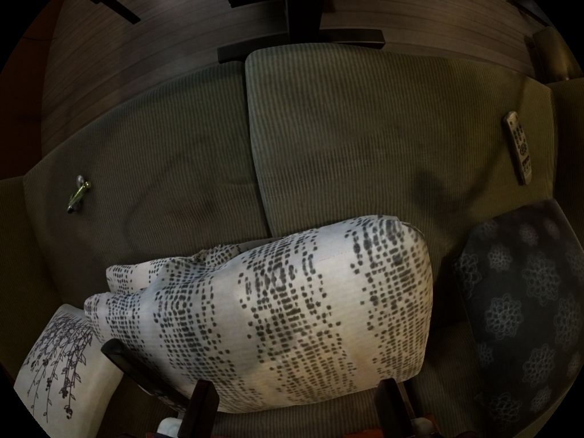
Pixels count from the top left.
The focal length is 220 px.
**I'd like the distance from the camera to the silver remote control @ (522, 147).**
That's 26.0 cm.

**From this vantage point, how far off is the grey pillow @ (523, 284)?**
I'd say 22.5 cm.

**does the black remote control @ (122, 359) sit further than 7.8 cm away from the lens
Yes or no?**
Yes.

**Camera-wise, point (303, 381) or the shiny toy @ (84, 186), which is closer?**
Pretty sure it's point (303, 381).

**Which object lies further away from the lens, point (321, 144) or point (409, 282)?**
Point (321, 144) is further away.

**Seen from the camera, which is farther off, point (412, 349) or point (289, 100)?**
Point (289, 100), it's more distant.

